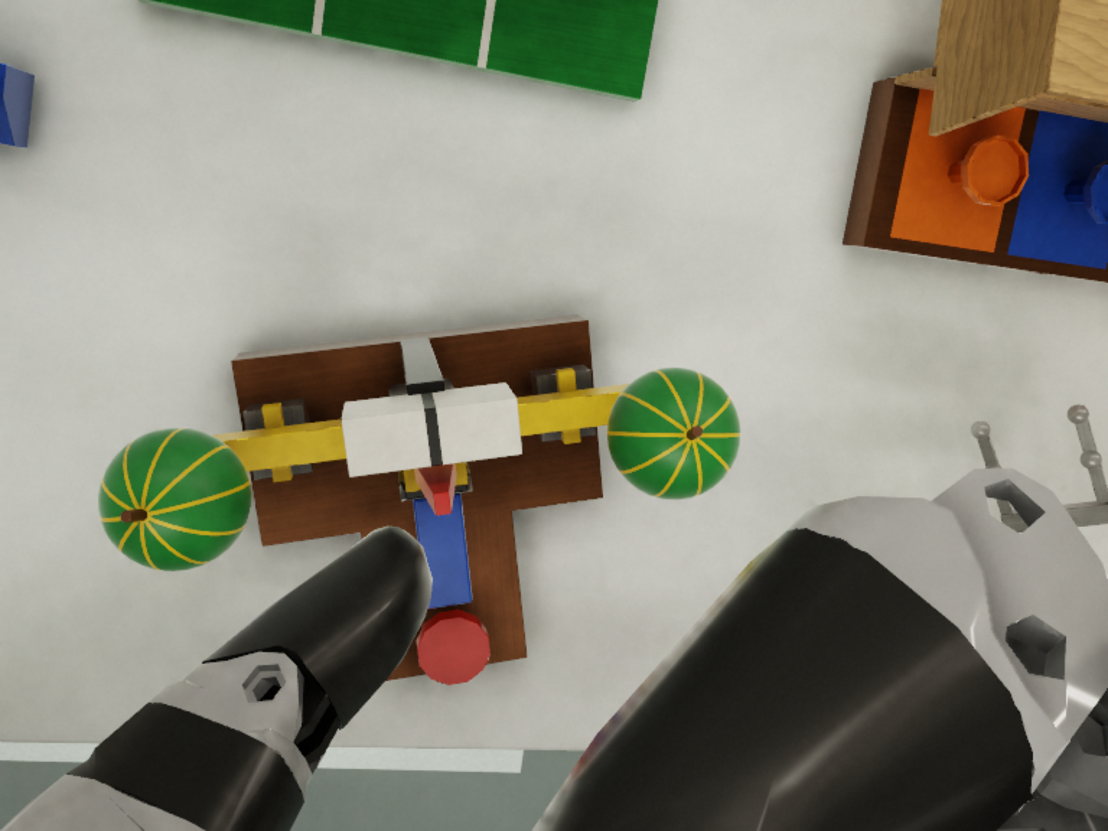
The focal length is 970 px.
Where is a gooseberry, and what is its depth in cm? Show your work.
Position in the image: (681, 446)
Endpoints: (607, 432), (741, 432)
Apparent size = 741 − 607 = 134 px
True size ≈ 3.9 cm
Distance from the camera = focal length × true size / apparent size = 970 × 3.9 / 134 = 28.2 cm
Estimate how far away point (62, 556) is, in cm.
35.8
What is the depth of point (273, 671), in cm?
10.3
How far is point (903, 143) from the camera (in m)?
0.360
